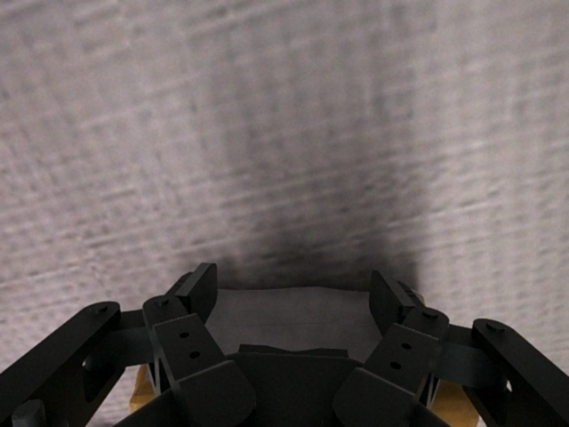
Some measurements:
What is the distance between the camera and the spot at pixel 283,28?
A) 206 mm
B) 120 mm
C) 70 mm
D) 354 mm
B) 120 mm
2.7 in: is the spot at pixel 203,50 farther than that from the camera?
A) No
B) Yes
B) Yes
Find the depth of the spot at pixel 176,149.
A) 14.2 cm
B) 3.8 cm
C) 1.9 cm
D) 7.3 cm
A) 14.2 cm
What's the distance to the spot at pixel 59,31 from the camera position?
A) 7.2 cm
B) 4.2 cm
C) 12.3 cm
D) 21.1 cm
C) 12.3 cm
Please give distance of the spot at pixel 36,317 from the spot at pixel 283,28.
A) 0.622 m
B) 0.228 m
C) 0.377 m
B) 0.228 m
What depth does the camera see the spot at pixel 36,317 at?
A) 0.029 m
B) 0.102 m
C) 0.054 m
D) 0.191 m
D) 0.191 m
